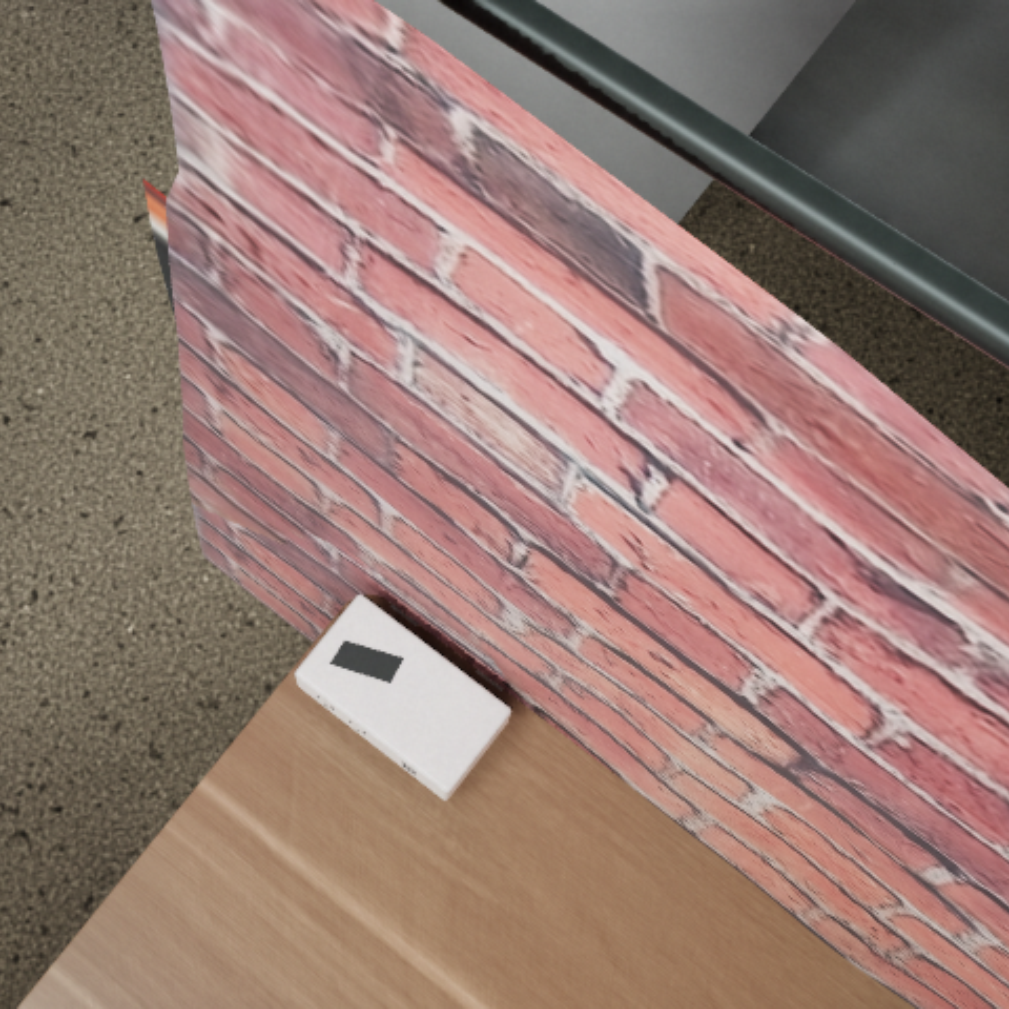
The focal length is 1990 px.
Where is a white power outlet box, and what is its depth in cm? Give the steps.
Position in the image: (450, 719)
Edge pixels: (325, 635), (481, 756)
Apparent span = √((481 - 325)² + (756 - 635)²) = 197 px
Real span ≈ 14.0 cm
Distance from the camera = focal length × real span / apparent span = 1990 × 14.0 / 197 = 141.4 cm
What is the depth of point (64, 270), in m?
2.539
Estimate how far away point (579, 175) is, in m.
0.714
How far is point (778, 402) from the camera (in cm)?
77.3
